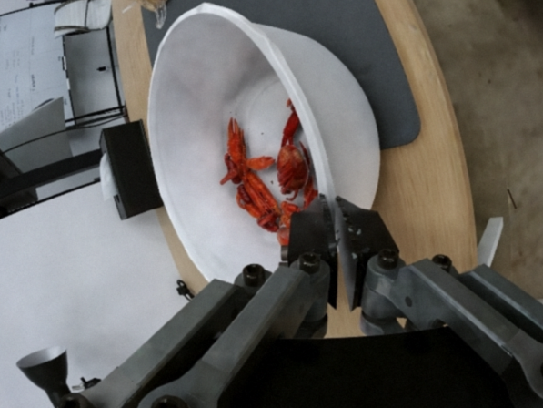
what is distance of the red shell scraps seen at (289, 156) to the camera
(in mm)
Approximately 215 millimetres.

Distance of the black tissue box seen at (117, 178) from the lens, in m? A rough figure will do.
Approximately 0.51 metres.

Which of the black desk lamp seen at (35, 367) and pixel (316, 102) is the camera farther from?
The black desk lamp seen at (35, 367).

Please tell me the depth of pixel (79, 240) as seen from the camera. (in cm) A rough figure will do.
Approximately 55 centimetres.

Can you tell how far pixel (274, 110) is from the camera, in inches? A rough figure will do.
Approximately 10 inches.

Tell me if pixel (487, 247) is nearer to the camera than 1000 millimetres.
Yes.

